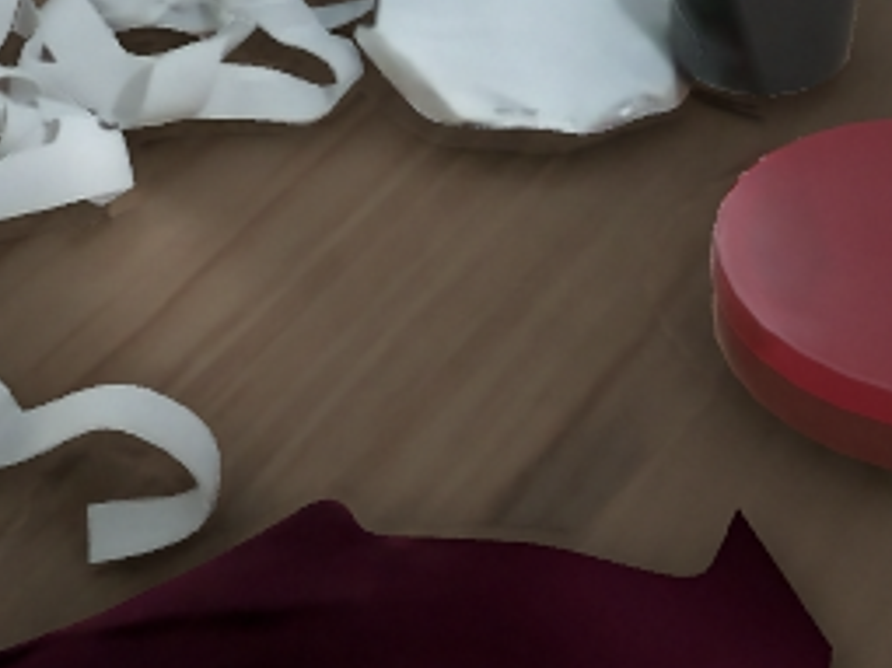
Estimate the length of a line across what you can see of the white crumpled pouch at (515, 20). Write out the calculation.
Physical span ≈ 9.4 cm
Edge pixels: (374, 16), (688, 26)
Apparent span = √((688 − 374)² + (26 − 16)²) = 314 px
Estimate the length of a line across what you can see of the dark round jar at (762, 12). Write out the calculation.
Physical span ≈ 5.1 cm
Edge pixels: (678, 8), (856, 18)
Apparent span = √((856 − 678)² + (18 − 8)²) = 178 px
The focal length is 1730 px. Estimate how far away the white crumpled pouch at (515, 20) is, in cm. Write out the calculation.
Depth = focal length × physical span / apparent span = 1730 × 9.4 / 314 = 51.8 cm
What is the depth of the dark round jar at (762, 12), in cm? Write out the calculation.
Depth = focal length × physical span / apparent span = 1730 × 5.1 / 178 = 49.6 cm
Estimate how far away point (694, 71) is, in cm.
50.8
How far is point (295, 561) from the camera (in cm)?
38.8
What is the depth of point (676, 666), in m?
0.35
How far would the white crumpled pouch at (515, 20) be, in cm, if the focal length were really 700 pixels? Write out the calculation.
Depth = focal length × physical span / apparent span = 700 × 9.4 / 314 = 21.0 cm
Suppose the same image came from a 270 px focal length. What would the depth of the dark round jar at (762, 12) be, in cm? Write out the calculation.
Depth = focal length × physical span / apparent span = 270 × 5.1 / 178 = 7.7 cm
